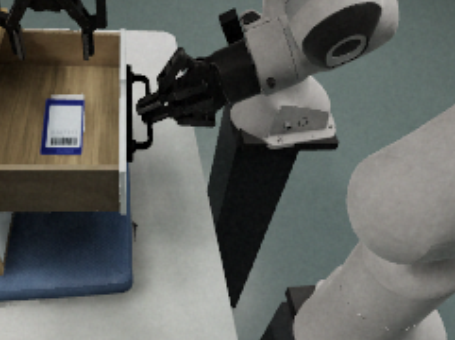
<question>For a 4 centimeters opening, is the product tag narrow enough?</question>
<answer>No</answer>
<question>what depth is the blue cushion at
(in cm) Number only.</question>
<answer>66.5</answer>
<question>i need the depth for the product tag
(in cm) Number only.</question>
<answer>63.4</answer>
<question>Report the point-to-point distance between the blue cushion at 59,257 and the product tag at 59,125. (in cm) Number only.</question>
<answer>19.2</answer>
